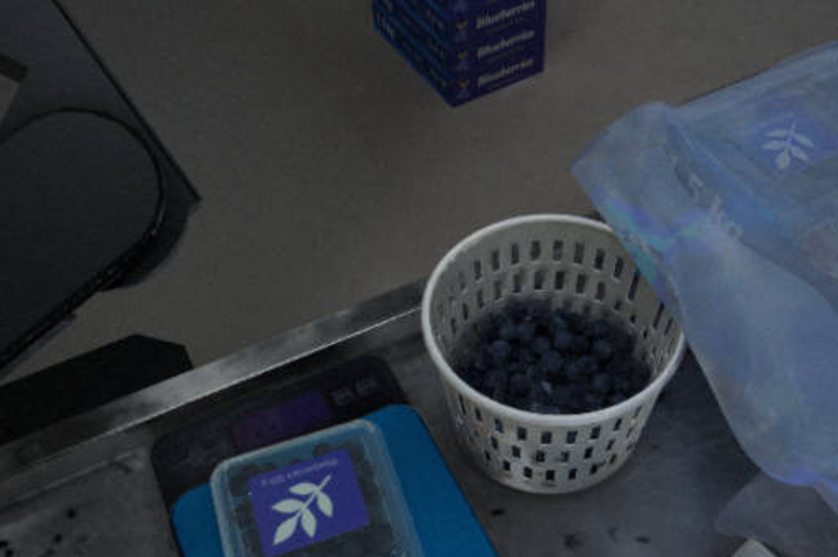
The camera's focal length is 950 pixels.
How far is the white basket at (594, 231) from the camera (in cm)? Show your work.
True span ~ 19.3 cm
Edges: (470, 236), (622, 463)
Apparent span = sqrt((622 - 470)**2 + (463 - 236)**2) = 273 px
Depth = focal length * true span / apparent span = 950 * 19.3 / 273 = 67.2 cm
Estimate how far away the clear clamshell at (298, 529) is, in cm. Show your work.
True span ~ 11.8 cm
Edges: (223, 552), (405, 497)
Apparent span = sqrt((405 - 223)**2 + (552 - 497)**2) = 190 px
Depth = focal length * true span / apparent span = 950 * 11.8 / 190 = 59.0 cm
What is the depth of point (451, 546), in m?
0.618
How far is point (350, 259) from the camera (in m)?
1.990
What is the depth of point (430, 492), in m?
0.643
